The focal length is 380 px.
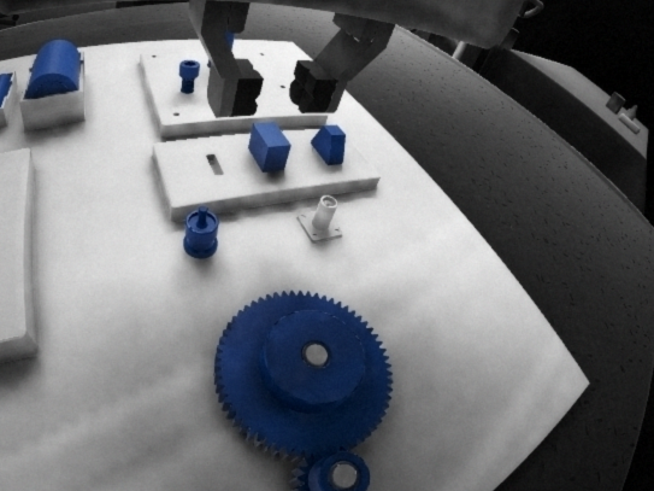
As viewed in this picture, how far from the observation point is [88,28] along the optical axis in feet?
0.941

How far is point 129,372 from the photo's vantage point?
11.1cm

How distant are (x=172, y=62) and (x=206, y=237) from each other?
0.582 feet

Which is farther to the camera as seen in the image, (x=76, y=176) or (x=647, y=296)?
(x=647, y=296)

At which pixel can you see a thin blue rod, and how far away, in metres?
[4, 88], 0.167 metres

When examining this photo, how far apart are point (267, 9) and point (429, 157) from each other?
33.9 cm

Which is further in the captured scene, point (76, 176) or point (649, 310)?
point (649, 310)

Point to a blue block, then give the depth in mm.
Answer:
(334, 150), 201 mm

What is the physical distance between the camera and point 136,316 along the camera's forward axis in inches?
4.93

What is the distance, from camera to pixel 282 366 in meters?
0.110

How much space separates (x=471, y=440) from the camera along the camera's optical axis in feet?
0.428

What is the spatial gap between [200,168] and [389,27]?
107mm

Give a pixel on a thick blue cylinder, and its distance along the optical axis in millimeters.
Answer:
(63, 69), 163 millimeters

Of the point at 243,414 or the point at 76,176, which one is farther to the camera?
the point at 76,176

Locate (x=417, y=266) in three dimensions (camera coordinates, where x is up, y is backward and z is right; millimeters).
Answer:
(-10, -186, 45)

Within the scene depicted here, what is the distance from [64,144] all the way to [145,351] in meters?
0.133

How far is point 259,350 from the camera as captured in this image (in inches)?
4.81

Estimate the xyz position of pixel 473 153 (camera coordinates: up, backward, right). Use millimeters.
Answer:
(78, -306, 127)

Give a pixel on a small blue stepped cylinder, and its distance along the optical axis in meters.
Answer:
(193, 241), 0.143 meters

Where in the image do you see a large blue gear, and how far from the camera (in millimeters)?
[274,329], 118 millimeters

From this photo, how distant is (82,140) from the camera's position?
0.175 meters

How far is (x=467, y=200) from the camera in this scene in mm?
251
